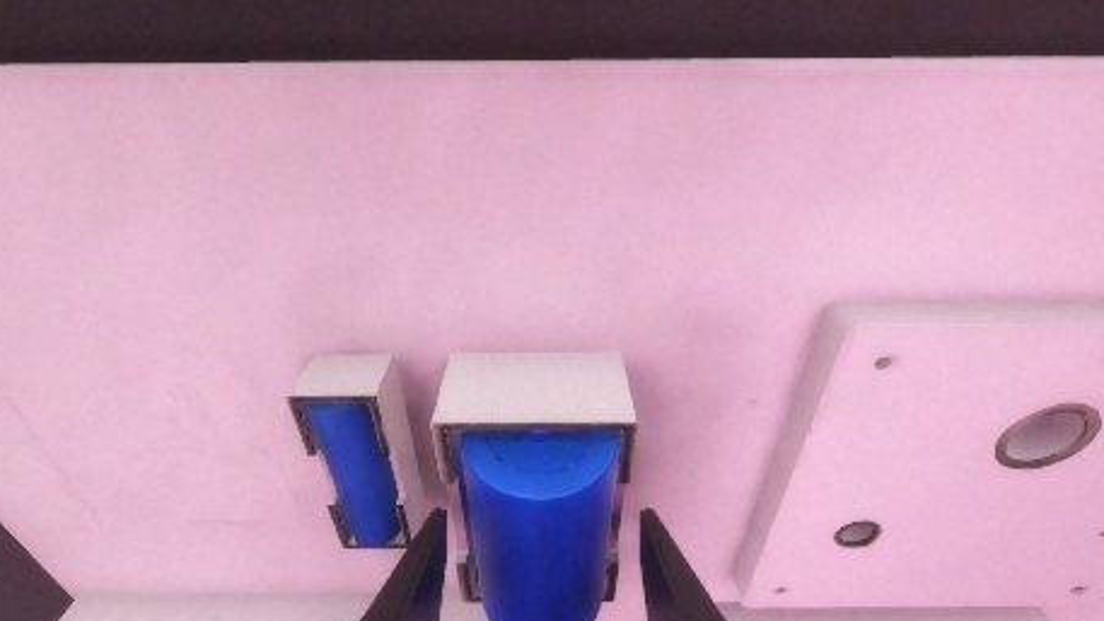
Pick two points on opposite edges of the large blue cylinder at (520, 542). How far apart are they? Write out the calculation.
Actual size ~ 2.8 cm
Edge pixels: (474, 542), (608, 542)
Size in pixels = 608 - 474 = 134 px
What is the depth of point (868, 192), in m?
0.084
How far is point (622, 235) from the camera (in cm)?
8.9
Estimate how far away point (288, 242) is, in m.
0.089
